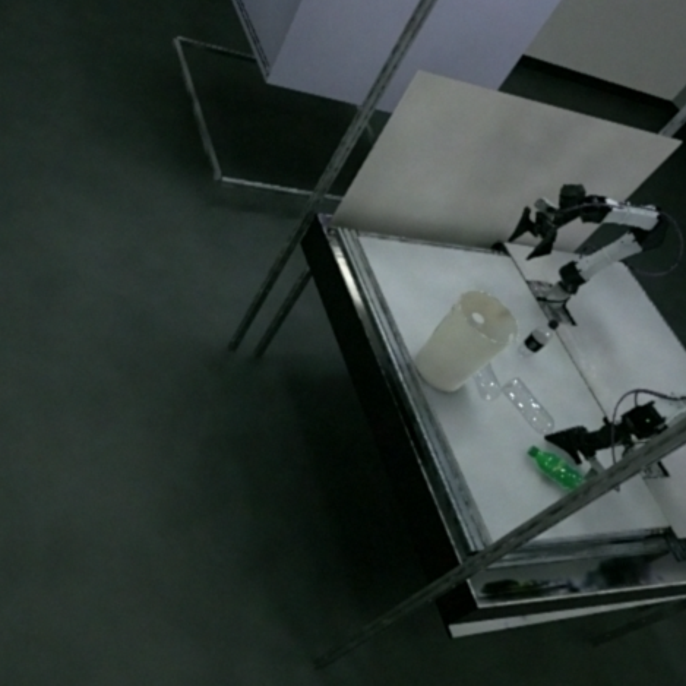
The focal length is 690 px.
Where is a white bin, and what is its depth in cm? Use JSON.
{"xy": [448, 347], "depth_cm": 191.5}
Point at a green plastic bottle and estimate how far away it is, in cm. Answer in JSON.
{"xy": [556, 462], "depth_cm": 193.7}
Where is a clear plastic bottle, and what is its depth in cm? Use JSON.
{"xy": [533, 413], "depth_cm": 204.0}
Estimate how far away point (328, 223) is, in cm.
239.5
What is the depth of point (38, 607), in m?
1.990
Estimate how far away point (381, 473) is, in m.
2.780
